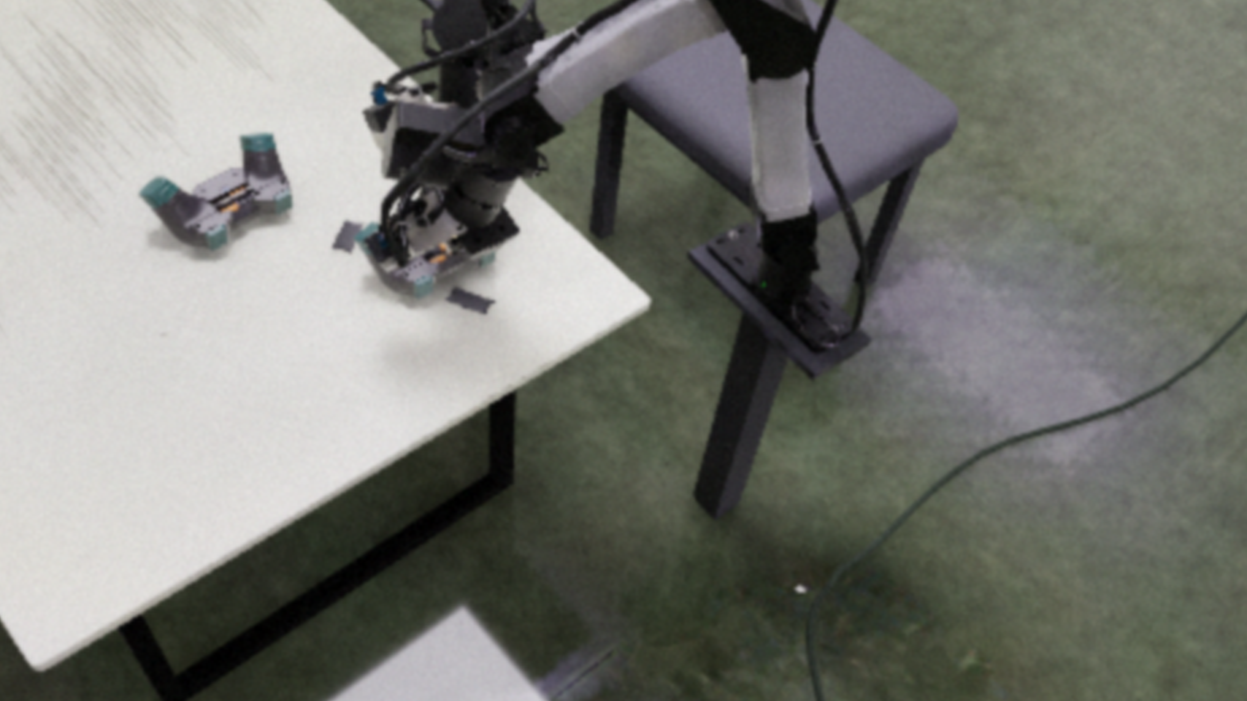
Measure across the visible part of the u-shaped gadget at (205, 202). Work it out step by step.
Physical size ≈ 14.3 cm
Opposite edges: (162, 224), (281, 166)
Size in pixels = √((281 − 162)² + (224 − 166)²) = 132 px
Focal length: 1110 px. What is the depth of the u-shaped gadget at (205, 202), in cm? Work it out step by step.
Depth = focal length × physical size ÷ size in pixels = 1110 × 14.3 ÷ 132 = 120.2 cm
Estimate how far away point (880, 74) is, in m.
1.71
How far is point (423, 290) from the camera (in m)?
1.22
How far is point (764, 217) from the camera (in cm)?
117.7
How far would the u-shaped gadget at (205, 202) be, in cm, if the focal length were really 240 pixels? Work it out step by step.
Depth = focal length × physical size ÷ size in pixels = 240 × 14.3 ÷ 132 = 26.0 cm
